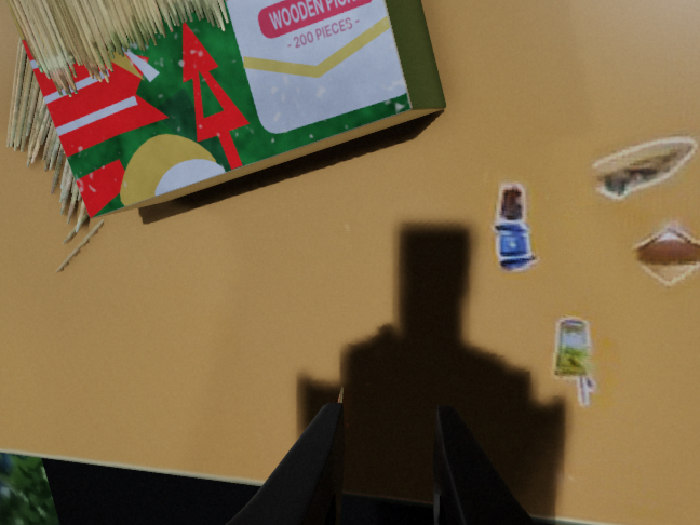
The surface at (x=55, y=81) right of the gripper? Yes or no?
No
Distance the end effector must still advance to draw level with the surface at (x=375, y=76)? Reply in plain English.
To be level with the surface at (x=375, y=76), the gripper must still advance 99 millimeters.
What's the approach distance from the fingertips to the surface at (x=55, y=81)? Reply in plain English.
In the gripper's forward direction, the gap from the tips to the surface at (x=55, y=81) measures 135 millimeters.
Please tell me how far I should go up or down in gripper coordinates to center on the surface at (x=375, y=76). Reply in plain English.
The TCP, moving up or down in gripper coordinates to center on the surface at (x=375, y=76), needs to go 42 millimeters up.
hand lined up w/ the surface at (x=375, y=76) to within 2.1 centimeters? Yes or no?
No
